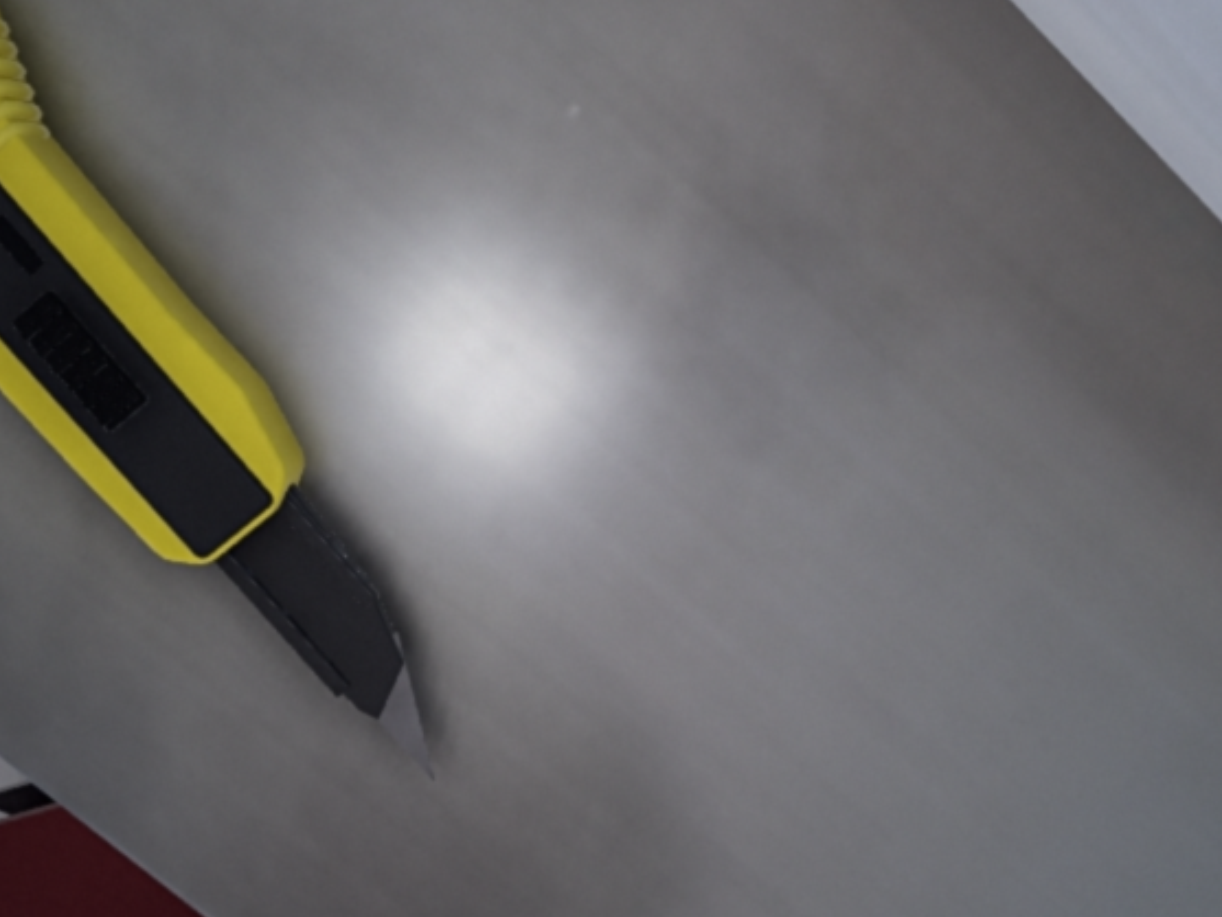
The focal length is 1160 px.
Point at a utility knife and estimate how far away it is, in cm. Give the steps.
Location: (178, 435)
Edge pixels: (57, 450), (221, 334)
Span in the image = sqrt((221 - 57)^2 + (450 - 334)^2) = 201 px
Real span ≈ 3.8 cm
Depth = focal length * real span / span in the image = 1160 * 3.8 / 201 = 21.9 cm
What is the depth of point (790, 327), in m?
0.227
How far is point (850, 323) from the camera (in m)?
0.227
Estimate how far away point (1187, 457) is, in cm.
23.2
